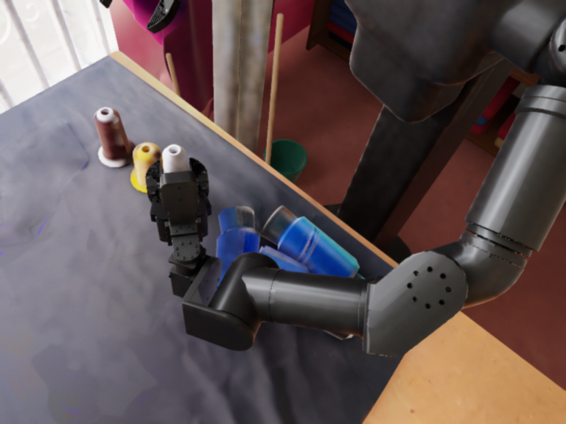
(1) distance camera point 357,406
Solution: 751 mm
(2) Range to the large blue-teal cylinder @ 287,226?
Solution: 834 mm
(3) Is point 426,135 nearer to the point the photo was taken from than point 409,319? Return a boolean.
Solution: False
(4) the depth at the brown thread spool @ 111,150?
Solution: 906 mm
